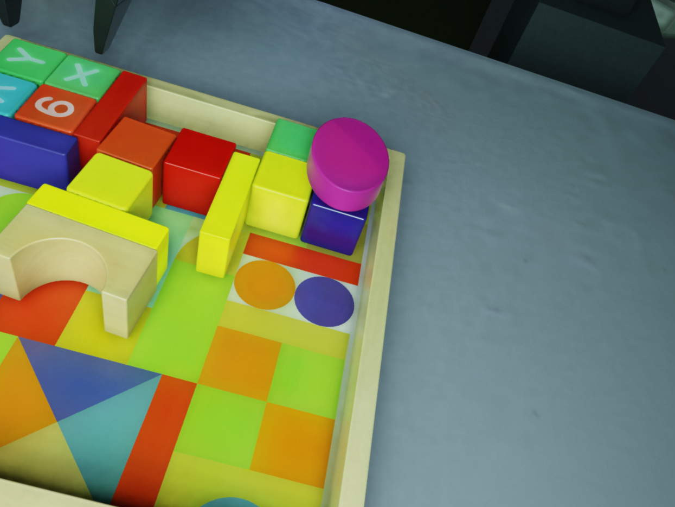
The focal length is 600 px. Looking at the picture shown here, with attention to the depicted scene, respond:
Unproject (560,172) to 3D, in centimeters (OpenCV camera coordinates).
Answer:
(15.9, -5.8, 43.1)

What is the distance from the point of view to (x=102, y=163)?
281mm

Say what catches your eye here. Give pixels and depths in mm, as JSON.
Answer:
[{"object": "red cube", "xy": [199, 163], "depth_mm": 297}, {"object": "wooden arch block", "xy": [20, 267], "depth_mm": 247}, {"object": "magenta round block", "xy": [354, 183], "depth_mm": 293}, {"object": "yellow cube", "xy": [272, 201], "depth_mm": 301}, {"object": "green cube", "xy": [89, 75], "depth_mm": 319}, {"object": "long yellow block", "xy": [127, 221], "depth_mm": 263}]

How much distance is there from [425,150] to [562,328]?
0.490 feet

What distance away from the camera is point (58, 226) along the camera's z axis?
0.25 meters

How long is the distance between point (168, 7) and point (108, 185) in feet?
0.75

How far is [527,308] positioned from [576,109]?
0.23m

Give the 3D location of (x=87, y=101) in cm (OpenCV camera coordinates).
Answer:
(-12.7, -7.7, 30.5)

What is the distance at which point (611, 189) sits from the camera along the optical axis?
1.422 feet

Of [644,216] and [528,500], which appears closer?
[528,500]

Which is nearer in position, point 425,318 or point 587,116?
point 425,318

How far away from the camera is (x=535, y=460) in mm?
278

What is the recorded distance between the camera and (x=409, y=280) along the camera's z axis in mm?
330

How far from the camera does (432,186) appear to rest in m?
0.39

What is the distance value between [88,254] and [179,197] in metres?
0.07

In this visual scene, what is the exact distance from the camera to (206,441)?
9.43 inches

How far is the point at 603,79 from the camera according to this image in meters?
0.66

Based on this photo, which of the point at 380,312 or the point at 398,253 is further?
the point at 398,253
